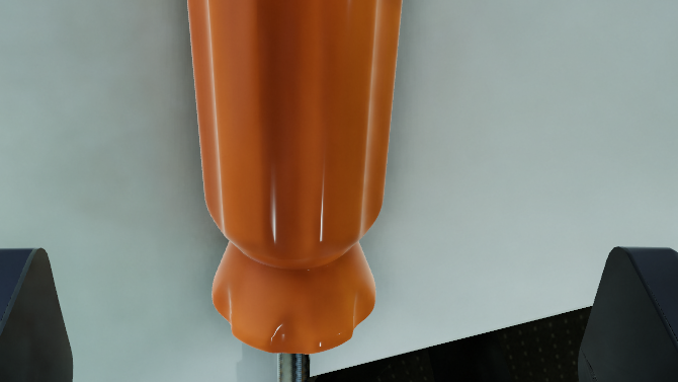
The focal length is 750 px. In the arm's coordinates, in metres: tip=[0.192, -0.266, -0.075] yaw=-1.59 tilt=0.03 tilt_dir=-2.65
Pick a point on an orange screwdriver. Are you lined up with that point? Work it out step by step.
Orange screwdriver: at (281, 24)
Where the gripper would land: (318, 191)
Gap right in the image ≈ -0.005 m
Gap up in the image ≈ 0.025 m
Image right, in the arm's axes = (cos(yaw), sin(yaw)) = (cos(-1.59), sin(-1.59)) = (-0.019, -1.000)
Image up, in the arm's axes = (-sin(yaw), cos(yaw)) = (1.000, -0.019)
Move = gap right · image right + gap up · image up = -0.005 · (-0.019, -1.000) + 0.025 · (1.000, -0.019) = (0.025, 0.005) m
Goal = tip + move = (0.192, -0.266) + (0.025, 0.005) = (0.217, -0.261) m
Length of the move = √(0.025² + 0.005²) = 0.025 m
Lined up (within 0.02 m)? 0.025 ≥ 0.02, so no
